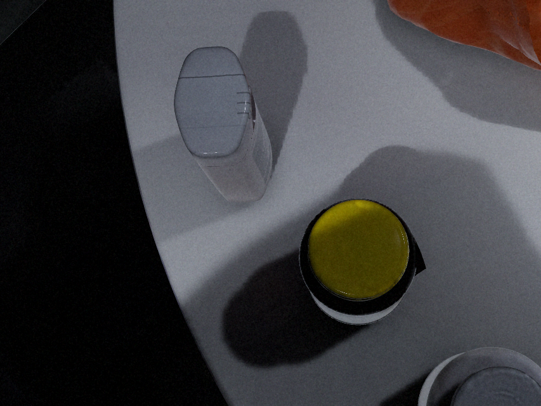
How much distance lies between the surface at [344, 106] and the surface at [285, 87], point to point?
Looks like 3.1 cm.
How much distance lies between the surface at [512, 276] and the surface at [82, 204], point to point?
Looks like 118.4 cm.
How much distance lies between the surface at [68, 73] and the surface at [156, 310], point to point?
Looks like 38.5 cm.
